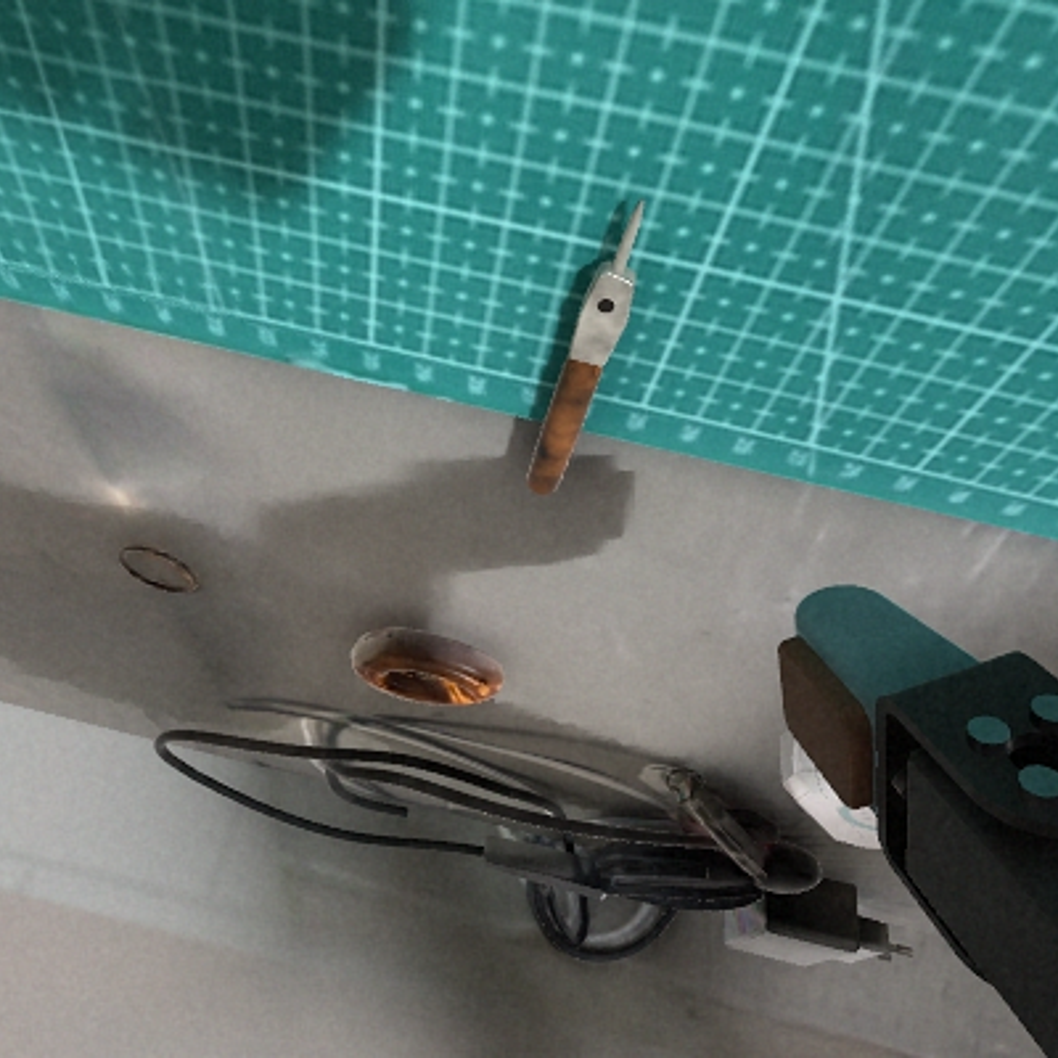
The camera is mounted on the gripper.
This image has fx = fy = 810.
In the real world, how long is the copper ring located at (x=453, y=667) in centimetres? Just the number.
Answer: 4.5
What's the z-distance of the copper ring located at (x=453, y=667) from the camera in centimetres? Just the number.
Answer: 23.0
